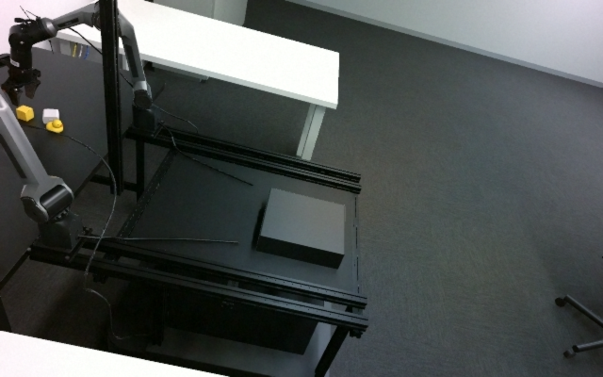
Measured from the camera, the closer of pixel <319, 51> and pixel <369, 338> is pixel <369, 338>.
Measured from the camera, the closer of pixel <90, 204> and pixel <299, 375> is pixel <299, 375>.
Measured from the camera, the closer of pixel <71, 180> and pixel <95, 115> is pixel <71, 180>.
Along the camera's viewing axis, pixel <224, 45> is 7.4 feet out.
